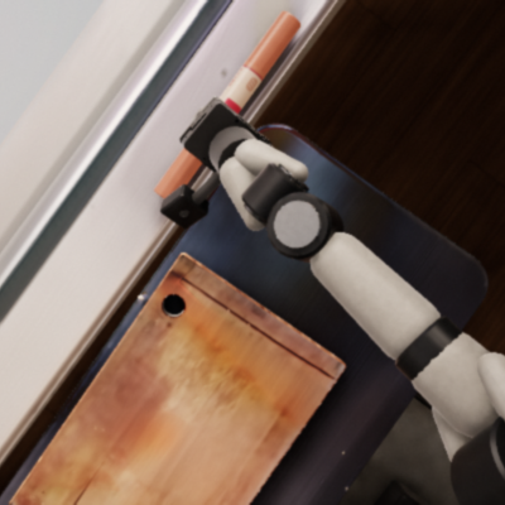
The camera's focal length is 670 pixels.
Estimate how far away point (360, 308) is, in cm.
60.4
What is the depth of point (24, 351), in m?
0.886
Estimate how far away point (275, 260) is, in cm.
88.5
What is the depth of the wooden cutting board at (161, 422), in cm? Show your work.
Physical size ≈ 26.1 cm
Opposite edges: (96, 377), (260, 490)
Size in the image = √((260 - 96)² + (490 - 377)²) = 199 px
Distance = focal length × physical size / size in the image = 670 × 26.1 / 199 = 87.9 cm
